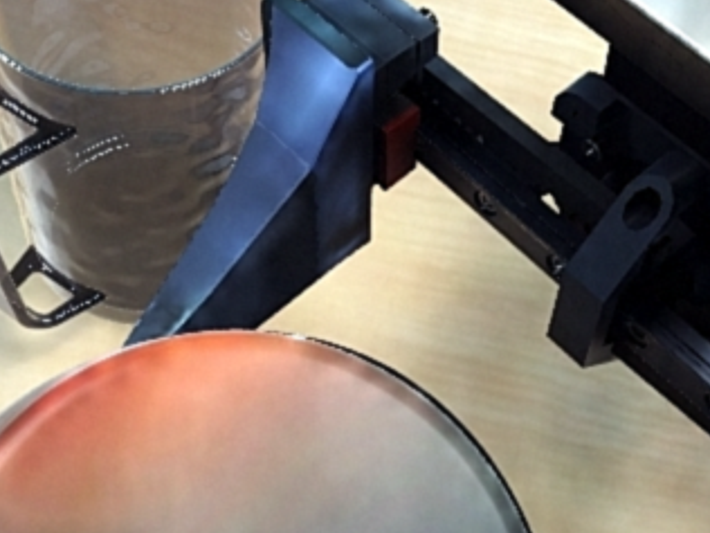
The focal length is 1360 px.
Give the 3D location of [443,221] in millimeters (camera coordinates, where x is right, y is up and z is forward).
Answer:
(27, 14, 417)

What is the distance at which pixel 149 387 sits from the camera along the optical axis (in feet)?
0.389

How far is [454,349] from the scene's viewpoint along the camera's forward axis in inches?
15.35

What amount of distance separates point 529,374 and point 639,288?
0.136 m

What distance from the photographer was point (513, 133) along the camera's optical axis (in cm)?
25.8

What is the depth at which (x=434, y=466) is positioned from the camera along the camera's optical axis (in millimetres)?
118

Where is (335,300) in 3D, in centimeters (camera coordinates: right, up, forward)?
(-0.5, -1.0, 39.8)

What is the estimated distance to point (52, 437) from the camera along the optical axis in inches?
4.60

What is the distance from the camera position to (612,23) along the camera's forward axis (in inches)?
7.48

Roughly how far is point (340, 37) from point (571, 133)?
50mm

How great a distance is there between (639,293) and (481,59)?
22.0 cm

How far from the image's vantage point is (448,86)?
0.867 feet

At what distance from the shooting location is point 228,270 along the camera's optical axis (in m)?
0.248

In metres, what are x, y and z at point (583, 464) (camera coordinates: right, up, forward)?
(0.063, -0.054, 0.371)

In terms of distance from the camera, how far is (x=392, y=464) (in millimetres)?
118
